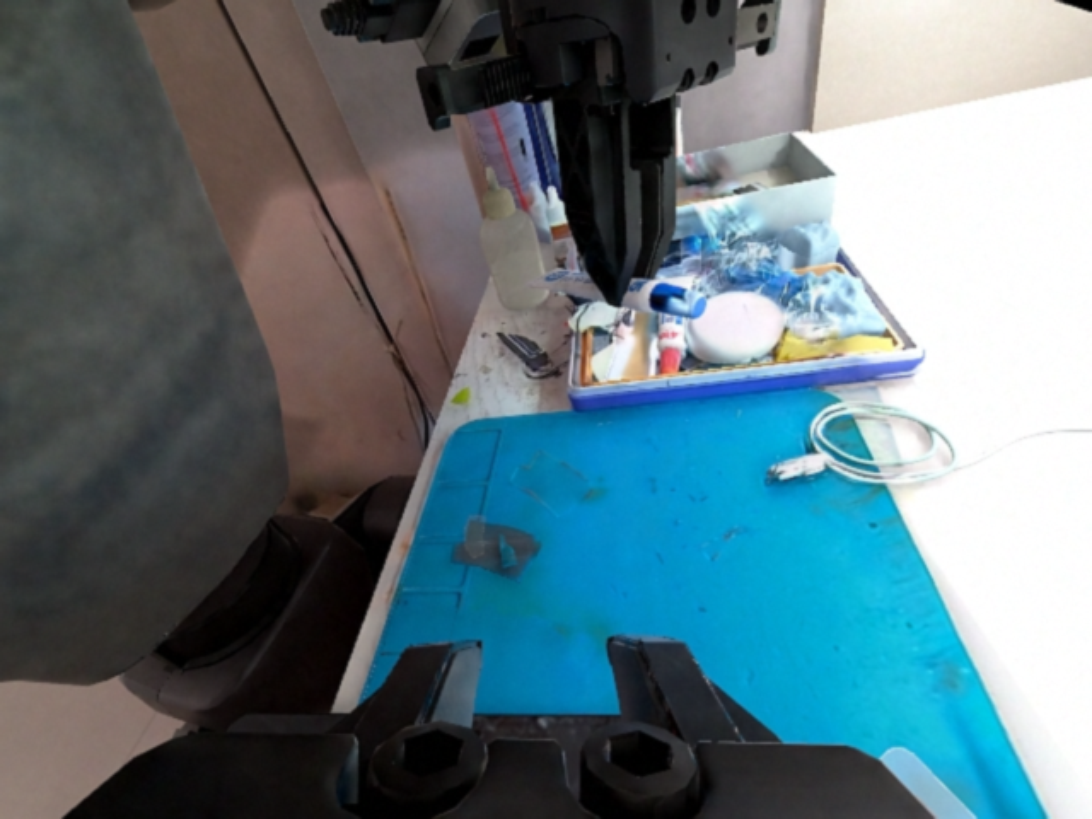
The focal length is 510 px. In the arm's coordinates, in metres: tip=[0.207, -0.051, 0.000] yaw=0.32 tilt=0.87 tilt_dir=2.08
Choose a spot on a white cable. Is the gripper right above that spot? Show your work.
White cable: at (785, 466)
Going straight down, the gripper lands at: (605, 765)
Offset right in the image ≈ 0.085 m
Offset up in the image ≈ 0.098 m
Image right, in the arm's axes = (cos(yaw), sin(yaw)) = (cos(0.32), sin(0.32)) = (0.949, 0.315)
Image up, in the arm's axes = (-sin(yaw), cos(yaw)) = (-0.315, 0.949)
Move = offset right × image right + offset up × image up = 0.085 × (0.949, 0.315) + 0.098 × (-0.315, 0.949) = (0.050, 0.120) m
New position = tip + move = (0.207, -0.051) + (0.050, 0.120) = (0.257, 0.069) m
Length of the move = √(0.050² + 0.120²) = 0.130 m
Lined up (within 0.02 m)? 0.130 ≥ 0.02, so no
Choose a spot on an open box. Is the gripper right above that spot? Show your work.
Open box: at (770, 209)
Going straight down, the gripper lands at: (605, 765)
Offset right in the image ≈ 0.129 m
Offset up in the image ≈ 0.262 m
Image right, in the arm's axes = (cos(yaw), sin(yaw)) = (cos(0.32), sin(0.32)) = (0.949, 0.315)
Image up, in the arm's axes = (-sin(yaw), cos(yaw)) = (-0.315, 0.949)
Move = offset right × image right + offset up × image up = 0.129 × (0.949, 0.315) + 0.262 × (-0.315, 0.949) = (0.040, 0.289) m
New position = tip + move = (0.207, -0.051) + (0.040, 0.289) = (0.247, 0.238) m
Length of the move = √(0.040² + 0.289²) = 0.292 m
Lined up (within 0.02 m)? 0.292 ≥ 0.02, so no
